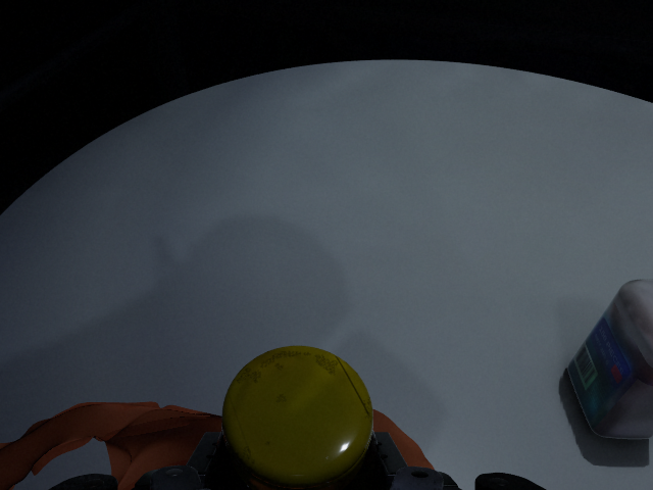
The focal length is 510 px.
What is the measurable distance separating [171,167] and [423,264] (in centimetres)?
27.9

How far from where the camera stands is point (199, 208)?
0.486 m

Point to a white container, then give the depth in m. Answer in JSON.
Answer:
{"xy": [631, 399], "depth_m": 0.308}

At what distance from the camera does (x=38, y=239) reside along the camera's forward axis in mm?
444

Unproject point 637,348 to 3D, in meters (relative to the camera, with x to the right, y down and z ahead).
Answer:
(0.176, 0.059, 0.299)

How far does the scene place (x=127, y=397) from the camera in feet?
1.118

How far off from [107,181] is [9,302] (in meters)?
0.164

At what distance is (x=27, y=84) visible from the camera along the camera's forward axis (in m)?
0.978

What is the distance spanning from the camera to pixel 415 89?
0.684 m

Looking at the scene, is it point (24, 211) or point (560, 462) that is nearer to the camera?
point (560, 462)

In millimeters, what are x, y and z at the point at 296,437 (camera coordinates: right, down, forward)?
(-8, 48, 127)

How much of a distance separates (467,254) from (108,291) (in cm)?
31.0

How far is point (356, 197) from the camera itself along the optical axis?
1.679 ft

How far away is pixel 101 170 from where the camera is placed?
0.520m

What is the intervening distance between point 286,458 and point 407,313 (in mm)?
295

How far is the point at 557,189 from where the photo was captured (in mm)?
540

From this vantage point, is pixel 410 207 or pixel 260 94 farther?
pixel 260 94

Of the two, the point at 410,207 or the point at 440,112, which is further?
the point at 440,112
